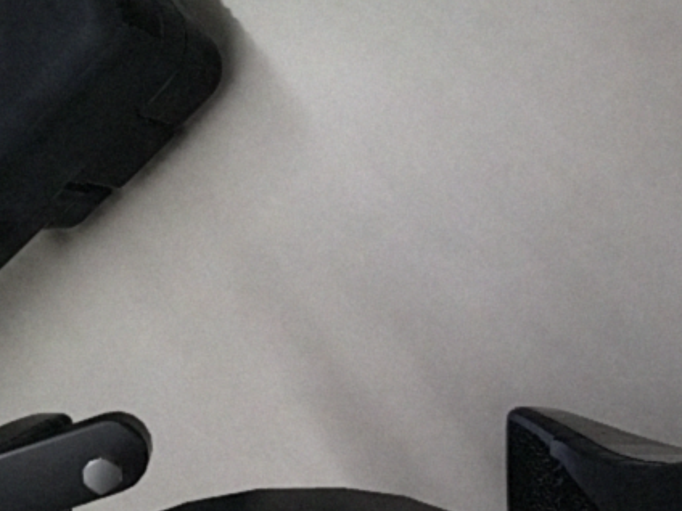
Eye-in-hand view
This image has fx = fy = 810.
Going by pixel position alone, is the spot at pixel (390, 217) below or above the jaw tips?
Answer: above
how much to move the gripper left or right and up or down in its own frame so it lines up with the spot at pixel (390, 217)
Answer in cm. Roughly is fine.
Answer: right 3 cm; up 4 cm
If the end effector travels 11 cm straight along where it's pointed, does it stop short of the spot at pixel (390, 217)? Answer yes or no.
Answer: no
